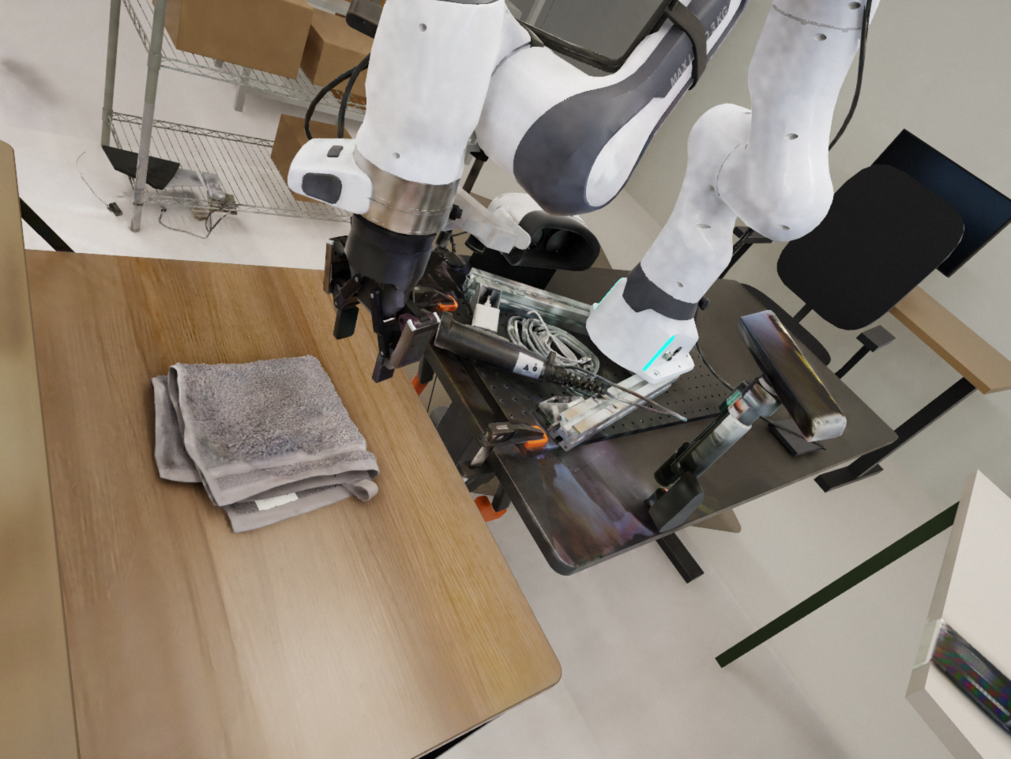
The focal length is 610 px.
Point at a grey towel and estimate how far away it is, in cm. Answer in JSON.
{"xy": [246, 438], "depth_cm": 60.2}
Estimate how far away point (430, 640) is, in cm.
56.9
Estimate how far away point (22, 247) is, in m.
0.504
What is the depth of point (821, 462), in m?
1.201
